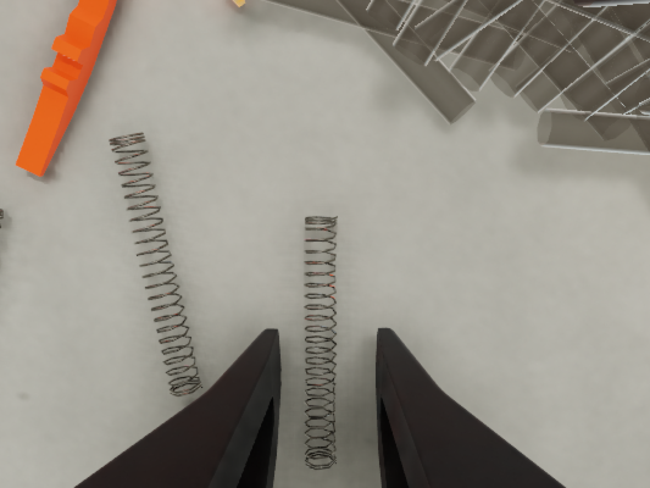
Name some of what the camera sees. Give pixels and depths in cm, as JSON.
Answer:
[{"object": "grey spring", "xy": [326, 221], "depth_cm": 13.4}, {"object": "loose orange rod", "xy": [39, 147], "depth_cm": 12.8}]

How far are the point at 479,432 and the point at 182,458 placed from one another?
0.039 metres

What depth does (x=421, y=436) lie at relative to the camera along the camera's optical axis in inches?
3.22

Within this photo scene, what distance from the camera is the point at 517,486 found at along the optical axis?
7.0cm

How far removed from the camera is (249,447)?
0.096 meters

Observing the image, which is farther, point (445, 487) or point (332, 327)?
point (332, 327)

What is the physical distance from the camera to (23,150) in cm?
12.8

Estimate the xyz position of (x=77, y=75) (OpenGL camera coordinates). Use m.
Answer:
(-0.050, 0.034, -0.124)

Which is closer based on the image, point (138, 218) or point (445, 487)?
point (445, 487)

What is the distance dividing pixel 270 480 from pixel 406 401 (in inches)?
1.60

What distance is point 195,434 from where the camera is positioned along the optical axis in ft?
0.272

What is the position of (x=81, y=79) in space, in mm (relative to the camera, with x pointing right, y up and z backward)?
(-50, 34, -126)

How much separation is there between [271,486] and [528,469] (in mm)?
62

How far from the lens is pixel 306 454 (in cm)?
14.0

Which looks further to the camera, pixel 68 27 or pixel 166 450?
pixel 68 27

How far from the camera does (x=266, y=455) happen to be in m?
0.117

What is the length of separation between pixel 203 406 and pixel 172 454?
0.046 ft

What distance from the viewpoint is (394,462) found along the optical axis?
0.115 m
